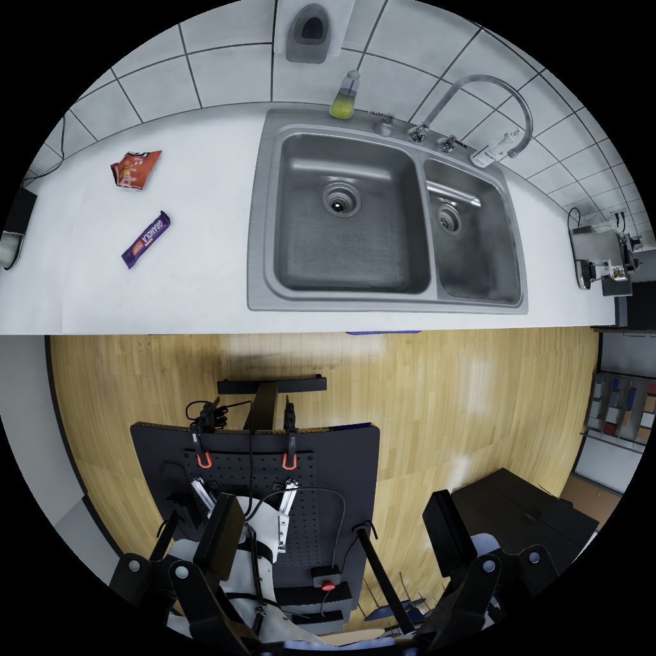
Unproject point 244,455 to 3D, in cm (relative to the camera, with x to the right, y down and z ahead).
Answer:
(-17.5, 26.7, 41.9)

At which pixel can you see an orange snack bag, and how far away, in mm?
(127, 168), 299 mm

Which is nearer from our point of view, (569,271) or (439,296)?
(439,296)

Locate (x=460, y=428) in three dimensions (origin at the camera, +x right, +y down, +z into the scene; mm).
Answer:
(1049, 795, 1532)

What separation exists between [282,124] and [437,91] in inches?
16.82

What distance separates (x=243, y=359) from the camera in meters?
1.242

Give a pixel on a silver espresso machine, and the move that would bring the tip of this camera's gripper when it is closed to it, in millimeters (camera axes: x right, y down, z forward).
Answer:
(577, 237), offset (1246, -528, 527)

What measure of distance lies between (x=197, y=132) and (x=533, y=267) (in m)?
1.120

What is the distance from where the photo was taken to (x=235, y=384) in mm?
1143

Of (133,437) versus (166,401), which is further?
(166,401)

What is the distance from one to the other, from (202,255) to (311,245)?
10.86 inches

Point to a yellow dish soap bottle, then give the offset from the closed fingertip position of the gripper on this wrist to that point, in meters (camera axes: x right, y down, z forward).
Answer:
[346,100], offset (0.041, -0.635, 0.286)

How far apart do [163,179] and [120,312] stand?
0.324 meters

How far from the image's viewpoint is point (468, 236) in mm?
669

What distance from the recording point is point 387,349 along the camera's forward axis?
139.6cm

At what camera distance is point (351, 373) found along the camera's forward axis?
1356mm

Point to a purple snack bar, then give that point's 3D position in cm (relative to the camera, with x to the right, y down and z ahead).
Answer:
(140, 249), at (-39.3, -16.5, 36.0)

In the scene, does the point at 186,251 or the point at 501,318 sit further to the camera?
the point at 501,318

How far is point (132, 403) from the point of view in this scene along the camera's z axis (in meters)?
1.099

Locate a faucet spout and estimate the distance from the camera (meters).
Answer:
(444,100), 0.312 meters

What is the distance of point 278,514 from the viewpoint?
15.05 inches

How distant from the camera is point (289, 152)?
494 mm
